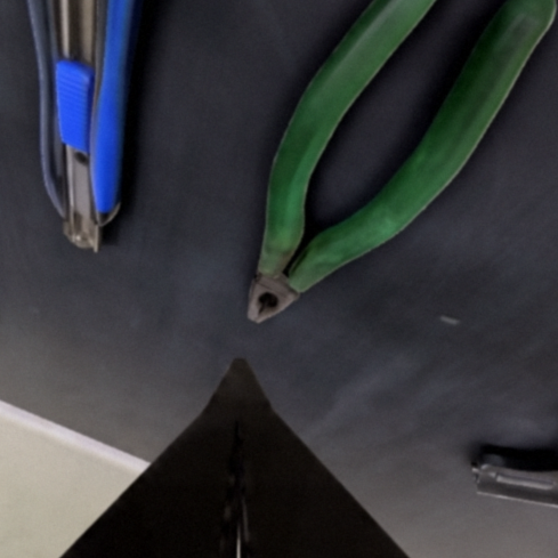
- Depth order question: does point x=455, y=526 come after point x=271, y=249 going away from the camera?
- yes
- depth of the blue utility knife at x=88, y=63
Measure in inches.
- around 4.5 in
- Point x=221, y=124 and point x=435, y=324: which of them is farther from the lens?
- point x=435, y=324
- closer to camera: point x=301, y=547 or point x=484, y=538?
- point x=301, y=547
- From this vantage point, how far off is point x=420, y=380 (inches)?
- around 8.7 in
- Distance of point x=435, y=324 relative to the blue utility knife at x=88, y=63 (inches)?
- around 7.5 in
